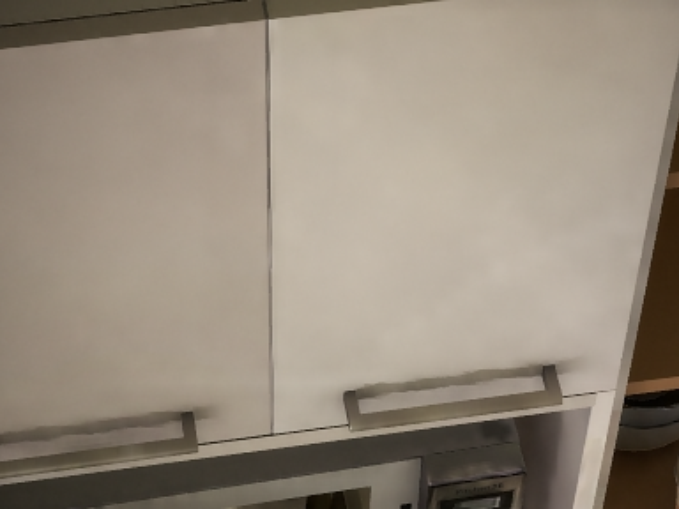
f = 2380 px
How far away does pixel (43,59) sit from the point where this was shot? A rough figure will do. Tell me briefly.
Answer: Approximately 1.5 m.
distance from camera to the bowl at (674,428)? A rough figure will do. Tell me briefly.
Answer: Maybe 2.3 m.
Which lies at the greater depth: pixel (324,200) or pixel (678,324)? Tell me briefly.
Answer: That would be pixel (678,324).
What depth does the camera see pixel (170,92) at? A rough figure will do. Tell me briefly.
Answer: 1.6 m or so.
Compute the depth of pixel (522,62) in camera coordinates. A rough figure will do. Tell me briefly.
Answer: Estimated at 1.6 m.
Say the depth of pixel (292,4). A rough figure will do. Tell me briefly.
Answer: Maybe 1.5 m.
